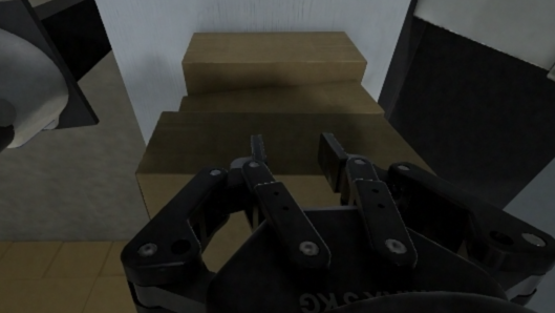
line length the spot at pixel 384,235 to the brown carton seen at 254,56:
27.9 centimeters
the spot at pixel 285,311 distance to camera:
6.8 centimeters
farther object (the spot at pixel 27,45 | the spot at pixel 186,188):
The spot at pixel 27,45
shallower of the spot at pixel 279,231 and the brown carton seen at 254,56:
The spot at pixel 279,231
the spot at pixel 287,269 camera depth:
7.9 centimeters
